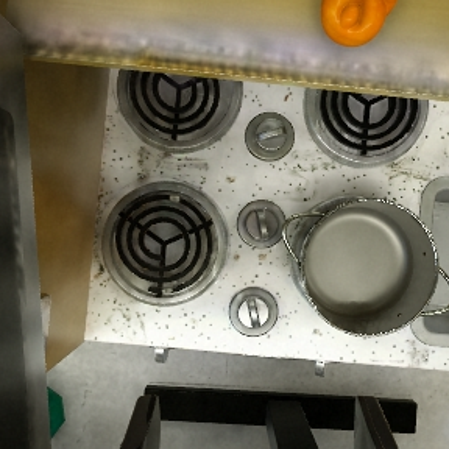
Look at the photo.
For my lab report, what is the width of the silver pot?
~137 mm

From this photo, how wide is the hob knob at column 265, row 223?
~34 mm

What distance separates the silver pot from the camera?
~521 mm

